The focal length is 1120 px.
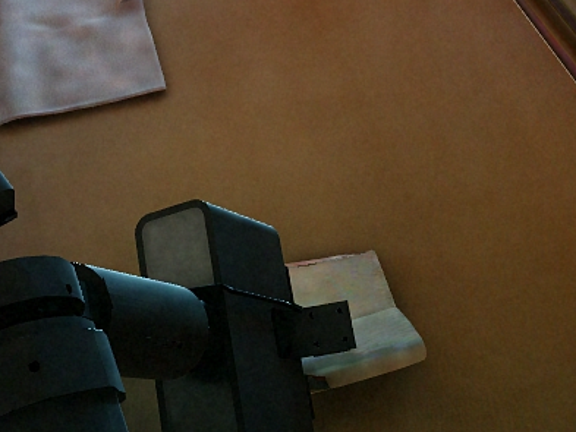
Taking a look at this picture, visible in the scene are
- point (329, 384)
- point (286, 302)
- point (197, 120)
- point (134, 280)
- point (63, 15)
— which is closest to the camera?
point (134, 280)

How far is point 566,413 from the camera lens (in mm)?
717

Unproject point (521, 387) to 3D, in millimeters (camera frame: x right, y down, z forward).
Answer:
(151, 111, 734)

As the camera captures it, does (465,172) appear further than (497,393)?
Yes

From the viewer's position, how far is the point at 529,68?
0.993 metres

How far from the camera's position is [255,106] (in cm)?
97.5

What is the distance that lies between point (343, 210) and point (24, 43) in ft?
1.254

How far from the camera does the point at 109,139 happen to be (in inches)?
37.49

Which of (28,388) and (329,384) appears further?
(329,384)

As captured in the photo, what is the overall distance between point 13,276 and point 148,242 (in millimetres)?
172

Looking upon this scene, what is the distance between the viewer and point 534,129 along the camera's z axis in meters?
0.929

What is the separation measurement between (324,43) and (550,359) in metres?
0.413

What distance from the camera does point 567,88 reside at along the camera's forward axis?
38.10 inches

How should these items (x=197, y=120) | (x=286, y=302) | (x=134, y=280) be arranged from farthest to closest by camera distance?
(x=197, y=120)
(x=286, y=302)
(x=134, y=280)

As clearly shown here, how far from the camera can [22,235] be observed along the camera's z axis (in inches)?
34.24

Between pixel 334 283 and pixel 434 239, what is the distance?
9.7 cm

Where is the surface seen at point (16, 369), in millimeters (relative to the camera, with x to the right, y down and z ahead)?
(-97, 55, 402)

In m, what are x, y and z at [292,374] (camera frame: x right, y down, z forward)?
(0.002, 0.086, 0.613)

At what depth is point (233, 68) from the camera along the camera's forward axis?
1.020 meters

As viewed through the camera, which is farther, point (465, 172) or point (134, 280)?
point (465, 172)

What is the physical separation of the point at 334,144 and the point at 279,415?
1.261 feet

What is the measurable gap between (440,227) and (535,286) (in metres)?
0.088

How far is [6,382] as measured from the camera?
0.400 m
